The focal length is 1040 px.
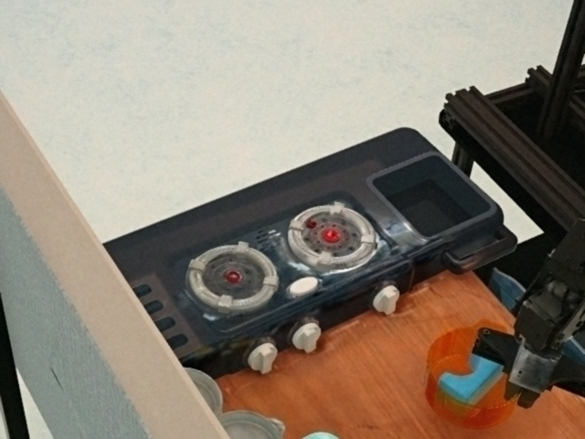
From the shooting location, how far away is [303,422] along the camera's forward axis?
93.4 centimetres

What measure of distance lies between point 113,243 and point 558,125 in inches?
21.13

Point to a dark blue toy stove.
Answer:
[209, 305]

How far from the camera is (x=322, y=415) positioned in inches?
37.02

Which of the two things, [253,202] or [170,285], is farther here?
[253,202]

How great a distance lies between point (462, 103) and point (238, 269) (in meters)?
0.36

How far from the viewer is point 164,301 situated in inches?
38.16

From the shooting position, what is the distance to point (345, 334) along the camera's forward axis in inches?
39.75

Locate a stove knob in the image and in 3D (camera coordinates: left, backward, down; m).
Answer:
(304, 341), at (-0.012, -0.978, 0.114)

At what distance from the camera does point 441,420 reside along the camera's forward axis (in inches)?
37.20

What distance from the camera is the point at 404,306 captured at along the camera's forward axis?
1040 mm

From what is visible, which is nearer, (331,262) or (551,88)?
(331,262)

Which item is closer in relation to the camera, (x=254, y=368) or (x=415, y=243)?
(x=254, y=368)

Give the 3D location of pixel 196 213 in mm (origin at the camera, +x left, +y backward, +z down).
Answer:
(97, -1055, -6)

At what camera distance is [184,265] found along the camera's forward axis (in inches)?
39.60

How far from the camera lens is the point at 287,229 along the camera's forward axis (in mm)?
1050

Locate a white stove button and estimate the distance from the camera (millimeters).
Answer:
[310,283], 994 millimeters

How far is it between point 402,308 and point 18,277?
0.37 meters

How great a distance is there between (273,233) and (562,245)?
34.6 cm

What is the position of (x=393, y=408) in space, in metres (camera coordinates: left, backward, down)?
(-0.092, -0.951, 0.172)
